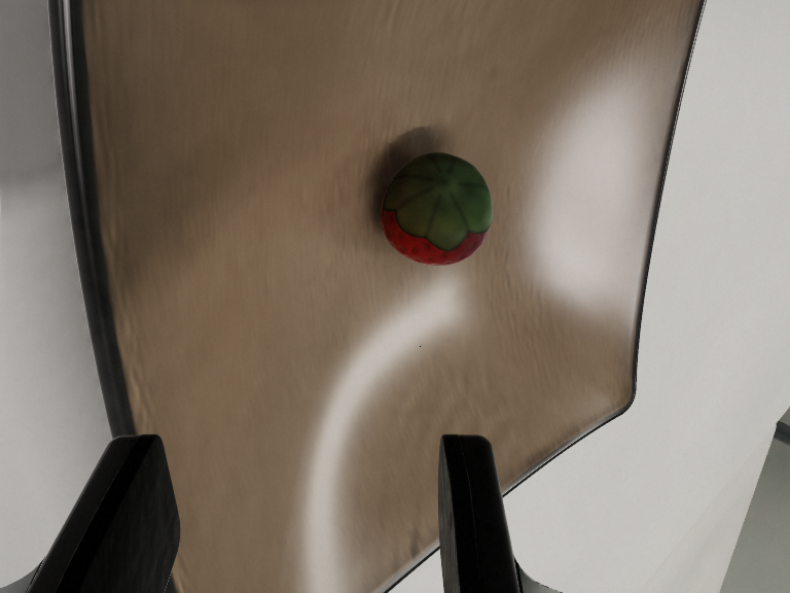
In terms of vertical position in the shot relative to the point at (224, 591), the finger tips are further up.
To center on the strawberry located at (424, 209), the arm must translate right.
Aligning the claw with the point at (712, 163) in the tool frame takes 21.1 cm right and 6.3 cm down.
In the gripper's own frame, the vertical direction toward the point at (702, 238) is down.
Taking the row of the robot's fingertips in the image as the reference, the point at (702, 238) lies above it.
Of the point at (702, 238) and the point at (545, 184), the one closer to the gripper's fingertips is the point at (545, 184).
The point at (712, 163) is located 41.3 cm from the end effector's fingertips.
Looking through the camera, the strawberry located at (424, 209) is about 19.5 cm away.
